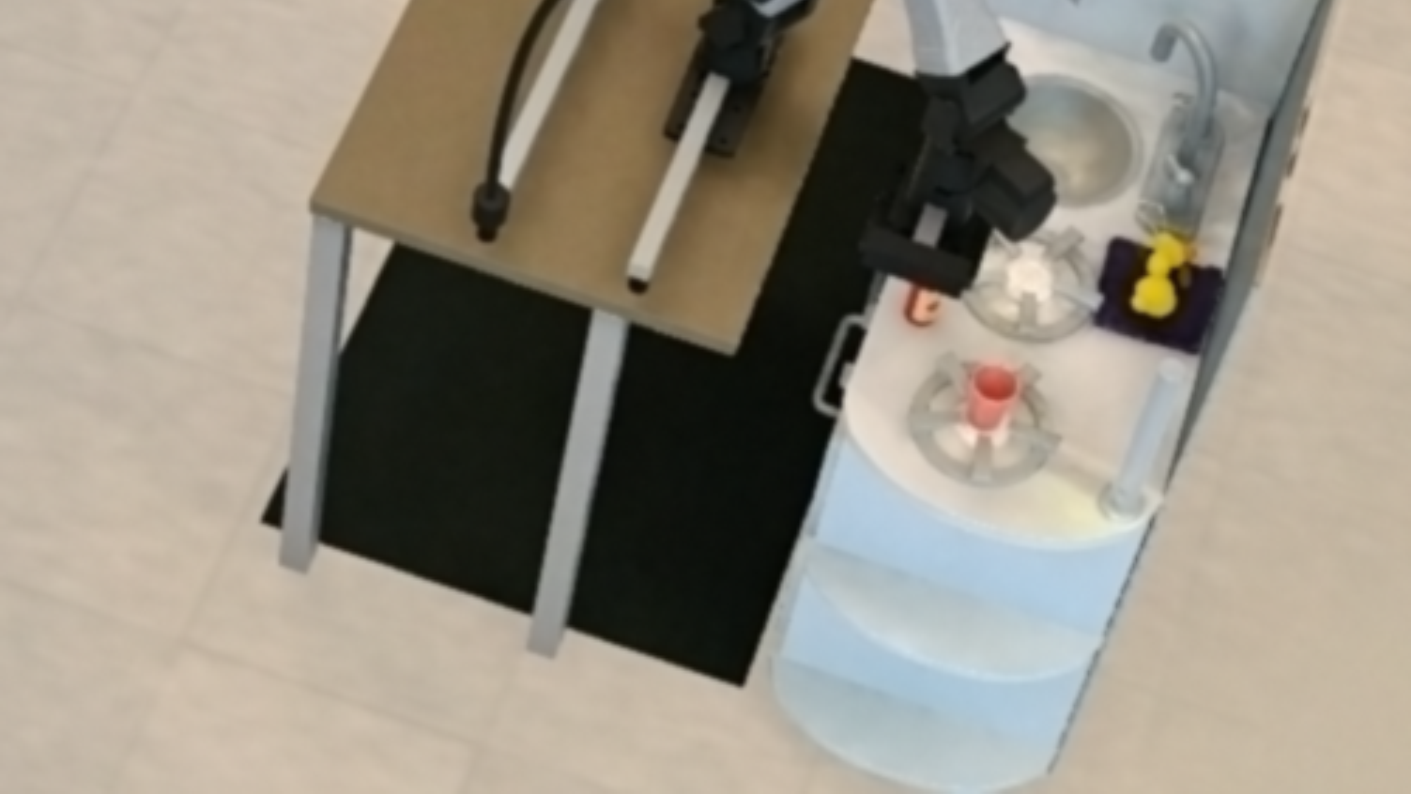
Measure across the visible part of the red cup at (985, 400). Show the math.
Physical size ~ 6.1 cm
Endpoints: (973, 427), (1003, 366)
Size in pixels = sqrt((1003 - 973)**2 + (427 - 366)**2) = 68 px
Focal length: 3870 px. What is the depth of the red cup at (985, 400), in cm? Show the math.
Depth = focal length * physical size / size in pixels = 3870 * 6.1 / 68 = 347.2 cm
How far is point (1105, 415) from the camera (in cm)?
350.1
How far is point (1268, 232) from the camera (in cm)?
325.9
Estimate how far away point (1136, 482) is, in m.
3.40
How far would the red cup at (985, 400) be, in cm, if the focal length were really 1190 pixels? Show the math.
Depth = focal length * physical size / size in pixels = 1190 * 6.1 / 68 = 106.8 cm
